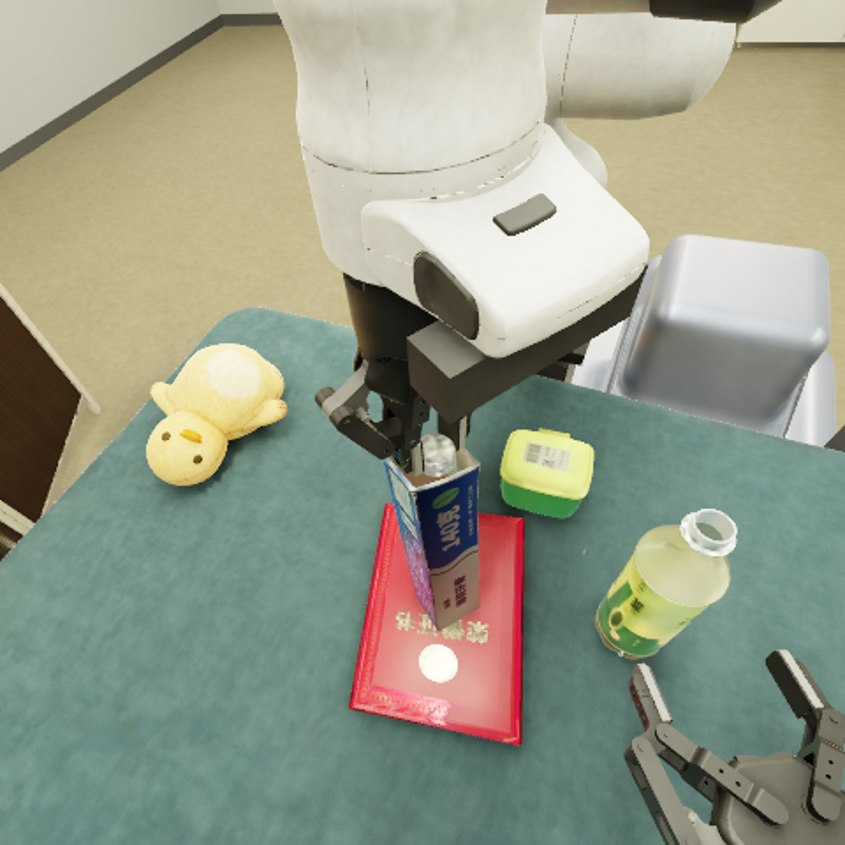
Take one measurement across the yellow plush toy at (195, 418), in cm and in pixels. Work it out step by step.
Actual span ≈ 19.0 cm
Edge pixels: (148, 457), (267, 361)
Span in pixels = sqrt((267 - 148)^2 + (457 - 361)^2) = 153 px
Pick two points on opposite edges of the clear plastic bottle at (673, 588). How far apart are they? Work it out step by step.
Actual span ≈ 6.4 cm
Edge pixels: (637, 545), (696, 616)
Span in pixels = sqrt((696 - 637)^2 + (616 - 545)^2) = 92 px
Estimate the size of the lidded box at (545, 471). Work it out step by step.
Actual span ≈ 8.9 cm
Edge pixels: (502, 463), (591, 481)
Span in pixels = sqrt((591 - 502)^2 + (481 - 463)^2) = 91 px
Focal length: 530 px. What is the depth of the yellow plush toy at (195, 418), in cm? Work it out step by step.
Depth = focal length * actual span / span in pixels = 530 * 19.0 / 153 = 65.8 cm
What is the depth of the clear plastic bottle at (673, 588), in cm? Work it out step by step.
Depth = focal length * actual span / span in pixels = 530 * 6.4 / 92 = 36.9 cm
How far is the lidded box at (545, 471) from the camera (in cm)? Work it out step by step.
Depth = focal length * actual span / span in pixels = 530 * 8.9 / 91 = 51.8 cm
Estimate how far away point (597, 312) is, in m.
0.197
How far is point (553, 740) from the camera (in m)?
0.463
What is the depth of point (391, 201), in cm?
17.5
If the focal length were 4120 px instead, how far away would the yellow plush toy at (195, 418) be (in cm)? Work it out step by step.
Depth = focal length * actual span / span in pixels = 4120 * 19.0 / 153 = 511.6 cm
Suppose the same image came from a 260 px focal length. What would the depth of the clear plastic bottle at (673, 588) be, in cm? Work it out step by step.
Depth = focal length * actual span / span in pixels = 260 * 6.4 / 92 = 18.1 cm
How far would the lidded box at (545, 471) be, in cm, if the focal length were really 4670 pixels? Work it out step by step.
Depth = focal length * actual span / span in pixels = 4670 * 8.9 / 91 = 456.7 cm
